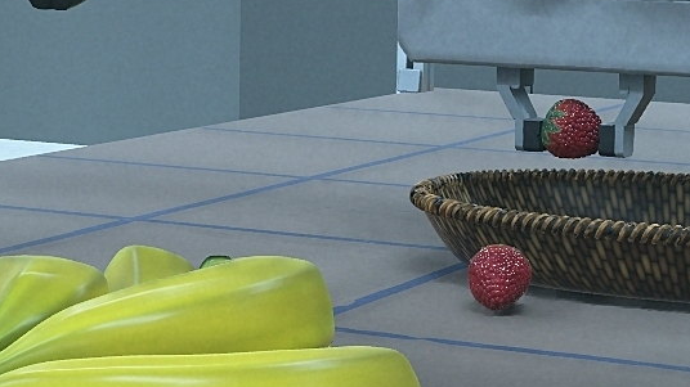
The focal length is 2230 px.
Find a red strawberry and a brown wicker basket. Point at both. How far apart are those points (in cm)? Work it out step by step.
Red strawberry: pixel (574, 118), depth ≈ 120.5 cm
Brown wicker basket: pixel (657, 234), depth ≈ 109.5 cm
Gap across the image ≈ 7.1 cm
Depth gap = 120.5 - 109.5 = 11.0 cm
Distance = √(gap across the image² + depth gap²) = √(7.1² + 11.0²) = 13.1 cm
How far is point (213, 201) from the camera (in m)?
1.457
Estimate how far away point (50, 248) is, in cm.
125.5
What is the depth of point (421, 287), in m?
1.166
